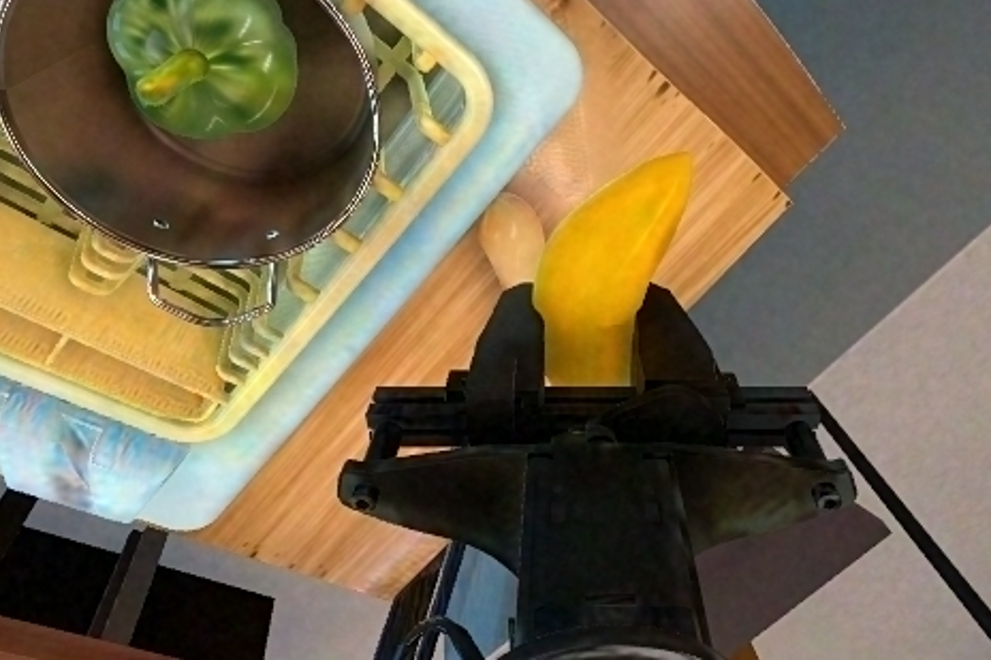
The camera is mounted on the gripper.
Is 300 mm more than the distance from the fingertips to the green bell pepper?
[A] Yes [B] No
[A]
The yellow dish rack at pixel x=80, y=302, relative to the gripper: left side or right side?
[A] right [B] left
[B]
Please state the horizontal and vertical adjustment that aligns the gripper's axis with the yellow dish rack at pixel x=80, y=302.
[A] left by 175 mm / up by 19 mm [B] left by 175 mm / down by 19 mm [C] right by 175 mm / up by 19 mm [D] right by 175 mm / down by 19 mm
[B]
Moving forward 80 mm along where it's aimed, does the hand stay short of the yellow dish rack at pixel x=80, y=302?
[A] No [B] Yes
[A]
